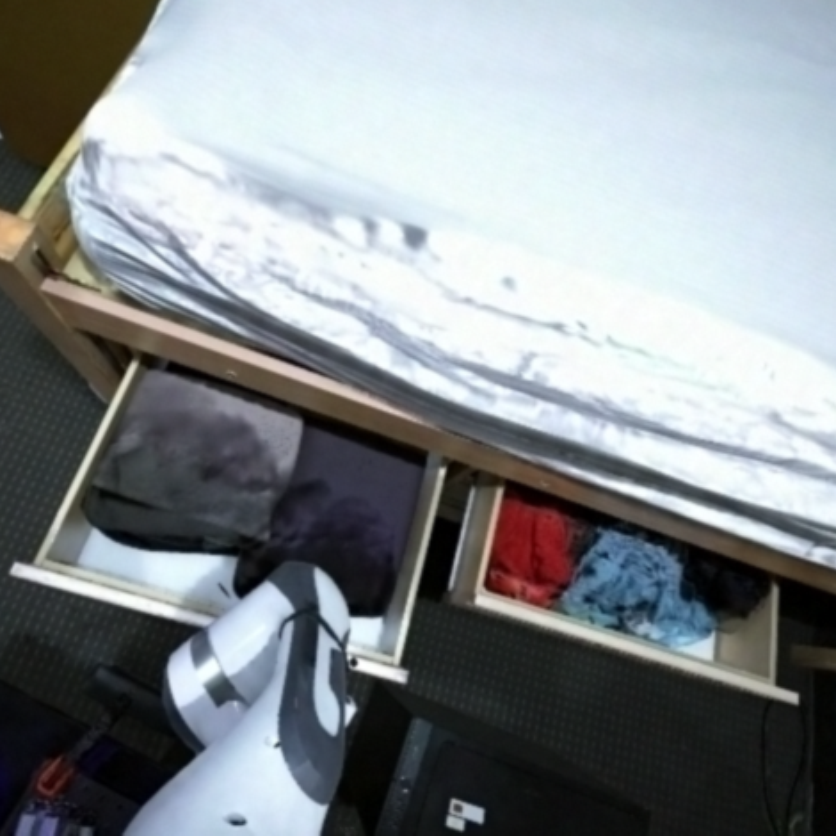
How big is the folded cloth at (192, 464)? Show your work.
Physical size: about 31.4 cm
Endpoints: (106, 443), (287, 488)
Size in pixels = sqrt((287 - 106)^2 + (488 - 443)^2) = 187 px
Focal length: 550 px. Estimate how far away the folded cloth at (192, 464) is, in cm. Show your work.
Distance from the camera = focal length * physical size / size in pixels = 550 * 31.4 / 187 = 92.4 cm
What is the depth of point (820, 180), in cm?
76.4
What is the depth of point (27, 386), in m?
1.585
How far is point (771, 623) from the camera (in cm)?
104.4
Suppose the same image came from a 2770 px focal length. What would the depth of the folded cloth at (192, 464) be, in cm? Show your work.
Distance from the camera = focal length * physical size / size in pixels = 2770 * 31.4 / 187 = 465.1 cm
